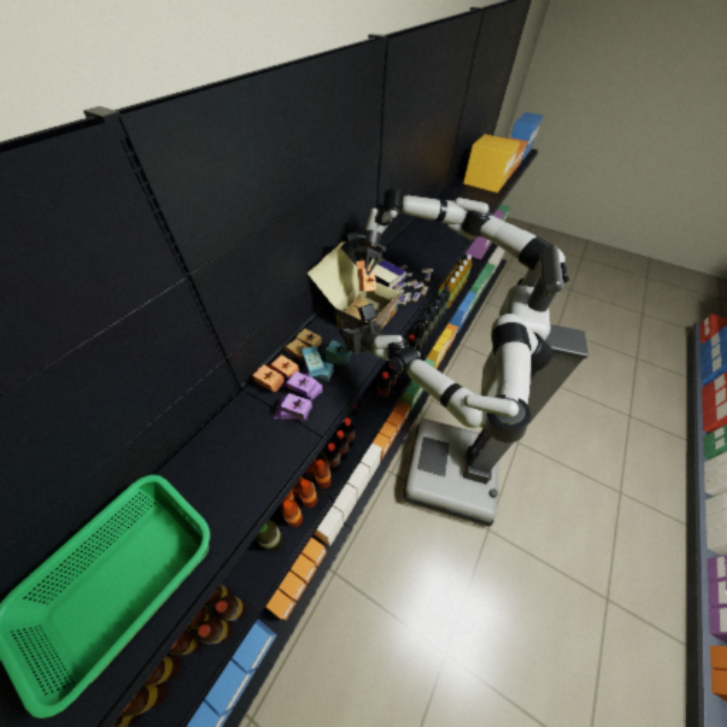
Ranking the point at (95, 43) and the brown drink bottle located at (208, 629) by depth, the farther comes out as the brown drink bottle located at (208, 629).
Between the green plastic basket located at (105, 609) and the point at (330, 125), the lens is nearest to the green plastic basket located at (105, 609).
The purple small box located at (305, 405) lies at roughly 101.6 centimetres from the camera.
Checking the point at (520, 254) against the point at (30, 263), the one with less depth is the point at (30, 263).
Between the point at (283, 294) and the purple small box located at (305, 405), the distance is 38.1 centimetres.
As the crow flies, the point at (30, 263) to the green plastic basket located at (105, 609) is 73.6 centimetres.
